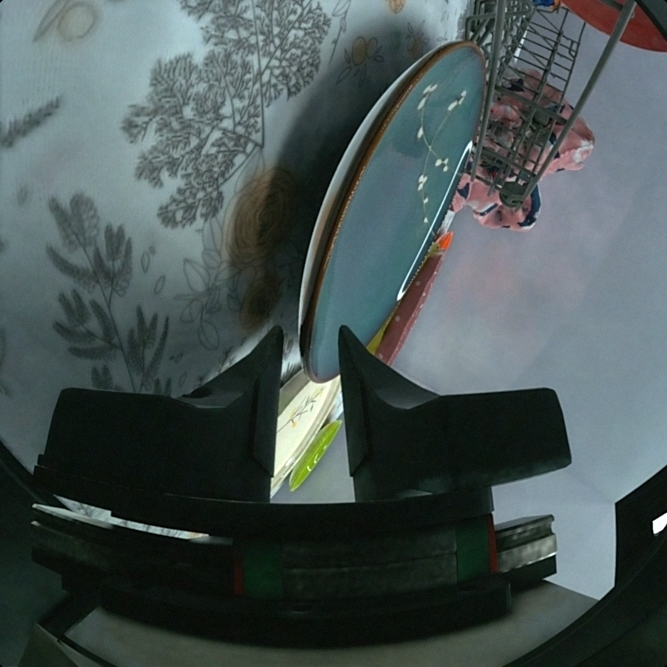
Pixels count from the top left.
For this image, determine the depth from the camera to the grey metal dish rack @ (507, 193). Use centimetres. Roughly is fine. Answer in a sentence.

The z-distance from the camera to the grey metal dish rack @ (507, 193) is 28 centimetres.

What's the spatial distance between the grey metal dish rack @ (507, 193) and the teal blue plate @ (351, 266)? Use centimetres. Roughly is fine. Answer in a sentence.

The grey metal dish rack @ (507, 193) and the teal blue plate @ (351, 266) sit about 21 centimetres from each other.

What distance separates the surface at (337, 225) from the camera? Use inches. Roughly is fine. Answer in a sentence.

Measured from the camera, the surface at (337, 225) is 3 inches away.

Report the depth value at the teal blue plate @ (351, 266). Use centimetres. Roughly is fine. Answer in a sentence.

The z-distance from the camera to the teal blue plate @ (351, 266) is 19 centimetres.

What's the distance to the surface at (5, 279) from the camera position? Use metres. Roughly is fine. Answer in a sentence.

Seen from the camera, the surface at (5, 279) lies at a depth of 0.04 metres.

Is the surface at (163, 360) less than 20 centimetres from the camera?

Yes.

